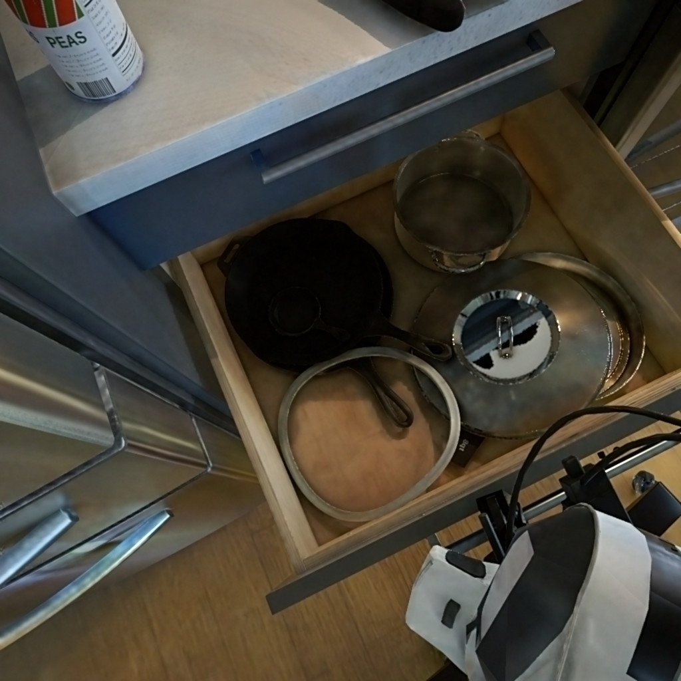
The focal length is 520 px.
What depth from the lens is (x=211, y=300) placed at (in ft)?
2.81

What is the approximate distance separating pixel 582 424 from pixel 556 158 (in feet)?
1.49

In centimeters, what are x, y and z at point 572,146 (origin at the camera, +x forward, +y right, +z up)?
(78.9, 35.0, 29.2)

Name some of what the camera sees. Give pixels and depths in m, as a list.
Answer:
- tiny cast iron skillet (304, 310): 0.869 m
- pale grey ring (374, 350): 0.821 m

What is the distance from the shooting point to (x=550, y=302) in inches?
30.35

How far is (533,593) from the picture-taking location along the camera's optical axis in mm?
262

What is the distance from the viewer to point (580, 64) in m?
0.64

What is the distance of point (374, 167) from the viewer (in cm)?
64.5

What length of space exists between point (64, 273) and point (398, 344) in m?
0.56

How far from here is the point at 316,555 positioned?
1.945 ft

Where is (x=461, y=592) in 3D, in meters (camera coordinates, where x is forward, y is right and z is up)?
(0.376, 0.087, -0.180)

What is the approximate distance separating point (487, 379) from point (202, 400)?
15.83 inches

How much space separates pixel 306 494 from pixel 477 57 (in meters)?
0.60

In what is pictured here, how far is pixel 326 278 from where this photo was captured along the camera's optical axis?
888mm

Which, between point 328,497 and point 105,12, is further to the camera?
point 328,497

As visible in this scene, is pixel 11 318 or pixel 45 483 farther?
pixel 45 483

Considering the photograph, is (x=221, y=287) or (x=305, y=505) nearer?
(x=305, y=505)

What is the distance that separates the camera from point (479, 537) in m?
0.55
